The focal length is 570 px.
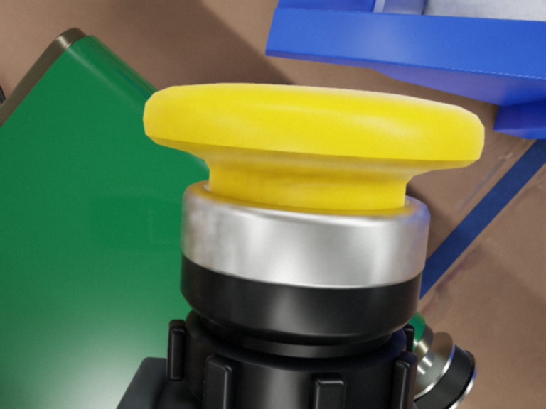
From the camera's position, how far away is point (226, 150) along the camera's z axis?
0.053 metres

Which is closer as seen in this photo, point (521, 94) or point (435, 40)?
point (435, 40)

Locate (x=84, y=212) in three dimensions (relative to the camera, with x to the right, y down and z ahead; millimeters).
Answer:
(-61, 3, 186)

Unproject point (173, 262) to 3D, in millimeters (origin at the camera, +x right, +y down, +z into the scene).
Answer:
(-33, 19, 188)

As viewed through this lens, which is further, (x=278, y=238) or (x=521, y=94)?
(x=521, y=94)

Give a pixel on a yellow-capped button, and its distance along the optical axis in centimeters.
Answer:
(288, 178), 5.8 centimeters

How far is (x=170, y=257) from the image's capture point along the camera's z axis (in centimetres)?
18.8

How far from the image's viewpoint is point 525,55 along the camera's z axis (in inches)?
5.43

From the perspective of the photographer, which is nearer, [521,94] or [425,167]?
[425,167]

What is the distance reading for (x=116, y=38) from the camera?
24.8cm

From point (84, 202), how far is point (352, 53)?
9.6 cm

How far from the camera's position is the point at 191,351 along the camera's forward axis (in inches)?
2.61

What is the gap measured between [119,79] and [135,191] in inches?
1.43

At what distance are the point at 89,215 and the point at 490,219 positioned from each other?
174 mm

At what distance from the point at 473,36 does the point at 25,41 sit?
0.623 feet

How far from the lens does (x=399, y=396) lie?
64mm

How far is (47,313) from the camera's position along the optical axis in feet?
0.622

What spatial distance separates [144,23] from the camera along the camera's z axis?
24.8cm
